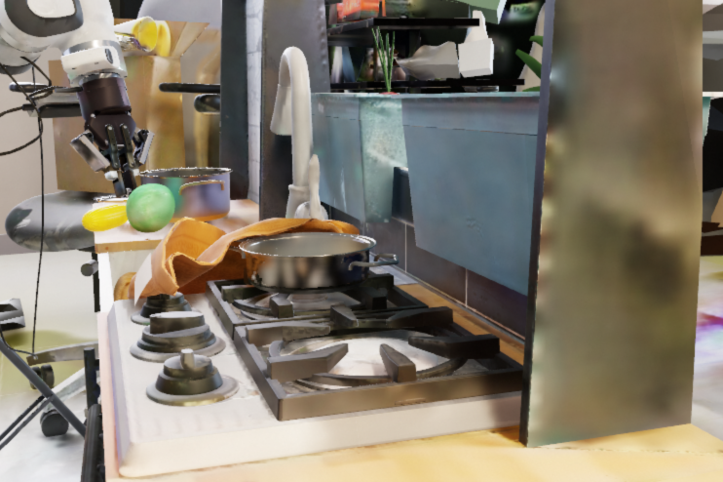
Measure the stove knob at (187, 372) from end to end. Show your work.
Real size: about 3.3 cm
Edges: (159, 372), (219, 372)
Apparent size = 219 - 159 = 60 px
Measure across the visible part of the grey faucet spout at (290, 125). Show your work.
Real size: about 14.5 cm
Edges: (287, 48), (294, 186)
Apparent size = sqrt((294 - 287)^2 + (186 - 48)^2) = 138 px
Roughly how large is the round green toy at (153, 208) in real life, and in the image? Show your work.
Real size: about 5.9 cm
Edges: (125, 208), (174, 208)
Apparent size = 174 - 125 = 49 px
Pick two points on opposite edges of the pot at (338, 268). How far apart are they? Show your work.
Real size: about 10.7 cm
Edges: (246, 263), (397, 263)
Apparent size = 397 - 246 = 151 px
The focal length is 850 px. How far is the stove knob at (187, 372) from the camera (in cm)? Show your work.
Depth = focal length * real size / apparent size = 850 * 3.3 / 60 = 46.8 cm
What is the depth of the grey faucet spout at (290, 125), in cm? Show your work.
Depth = focal length * real size / apparent size = 850 * 14.5 / 138 = 89.3 cm
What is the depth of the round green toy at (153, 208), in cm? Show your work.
Depth = focal length * real size / apparent size = 850 * 5.9 / 49 = 102.3 cm
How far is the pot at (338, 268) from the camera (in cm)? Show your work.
Depth = focal length * real size / apparent size = 850 * 10.7 / 151 = 60.2 cm
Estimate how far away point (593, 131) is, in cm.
40.1
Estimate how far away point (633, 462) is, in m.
0.397
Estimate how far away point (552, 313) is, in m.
0.409
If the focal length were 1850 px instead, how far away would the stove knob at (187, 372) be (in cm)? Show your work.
Depth = focal length * real size / apparent size = 1850 * 3.3 / 60 = 101.8 cm
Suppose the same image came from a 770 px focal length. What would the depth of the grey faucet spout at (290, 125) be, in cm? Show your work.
Depth = focal length * real size / apparent size = 770 * 14.5 / 138 = 80.9 cm
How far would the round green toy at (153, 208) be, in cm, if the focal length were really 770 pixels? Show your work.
Depth = focal length * real size / apparent size = 770 * 5.9 / 49 = 92.7 cm
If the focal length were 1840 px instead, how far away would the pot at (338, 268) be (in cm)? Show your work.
Depth = focal length * real size / apparent size = 1840 * 10.7 / 151 = 130.4 cm
